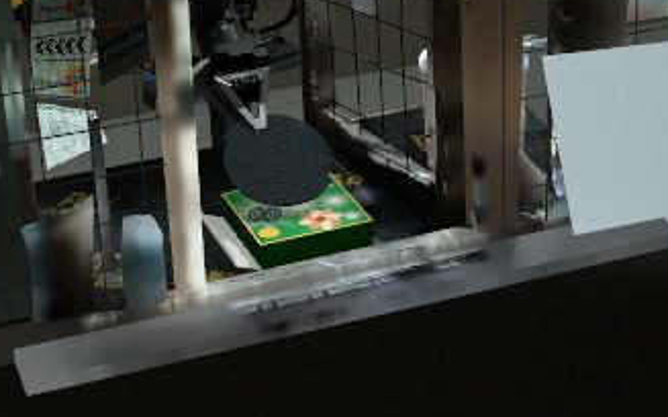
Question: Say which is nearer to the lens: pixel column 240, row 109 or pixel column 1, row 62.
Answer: pixel column 1, row 62

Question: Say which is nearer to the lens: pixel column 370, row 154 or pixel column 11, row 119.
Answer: pixel column 11, row 119

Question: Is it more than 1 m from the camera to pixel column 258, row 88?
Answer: yes

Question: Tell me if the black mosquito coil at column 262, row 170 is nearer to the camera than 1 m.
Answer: no

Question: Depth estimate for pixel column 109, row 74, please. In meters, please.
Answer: 2.01 m

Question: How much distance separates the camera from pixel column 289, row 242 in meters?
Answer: 2.16 m

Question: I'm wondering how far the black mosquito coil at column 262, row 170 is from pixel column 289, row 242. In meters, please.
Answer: 0.10 m

